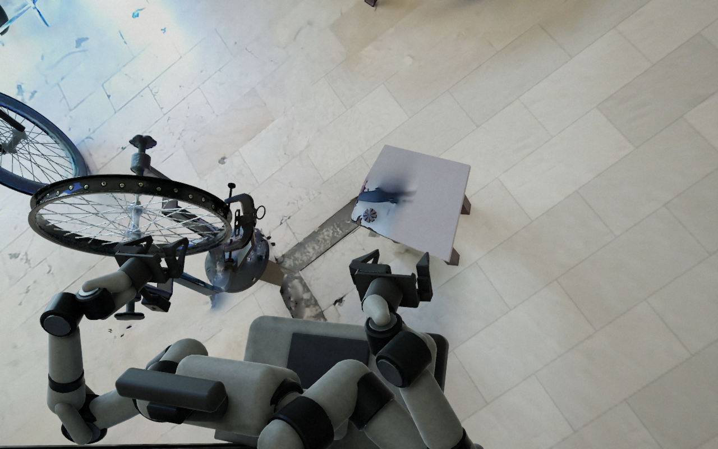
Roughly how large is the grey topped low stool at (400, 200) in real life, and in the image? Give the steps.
True size ≈ 24.9 cm
Endpoints: (360, 190), (459, 215)
Size in the image = √((459 - 360)² + (215 - 190)²) = 102 px
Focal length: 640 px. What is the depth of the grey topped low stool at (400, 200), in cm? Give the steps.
Depth = focal length · true size / size in the image = 640 · 24.9 / 102 = 156.2 cm
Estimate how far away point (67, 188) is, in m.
1.252
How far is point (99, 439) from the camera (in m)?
1.322
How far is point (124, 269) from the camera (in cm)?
120.7
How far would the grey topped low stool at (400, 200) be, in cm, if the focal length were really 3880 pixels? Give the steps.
Depth = focal length · true size / size in the image = 3880 · 24.9 / 102 = 947.2 cm
